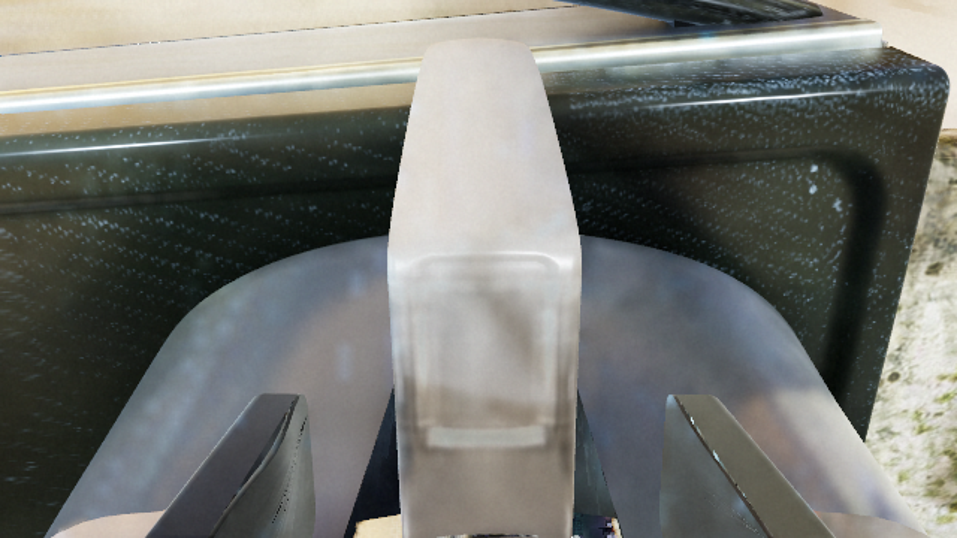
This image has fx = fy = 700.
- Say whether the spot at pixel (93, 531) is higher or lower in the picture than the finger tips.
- lower
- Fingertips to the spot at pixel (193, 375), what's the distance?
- 12.5 centimeters
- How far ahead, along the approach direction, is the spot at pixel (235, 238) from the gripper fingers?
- 16.8 centimeters
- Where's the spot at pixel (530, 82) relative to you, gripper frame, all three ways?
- right: 1.0 centimeters, then up: 5.4 centimeters, then forward: 6.8 centimeters
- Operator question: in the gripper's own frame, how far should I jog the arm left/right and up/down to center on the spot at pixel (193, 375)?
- left: 8.1 centimeters, then down: 2.5 centimeters
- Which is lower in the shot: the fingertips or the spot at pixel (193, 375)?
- the fingertips
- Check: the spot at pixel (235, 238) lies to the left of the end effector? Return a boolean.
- true
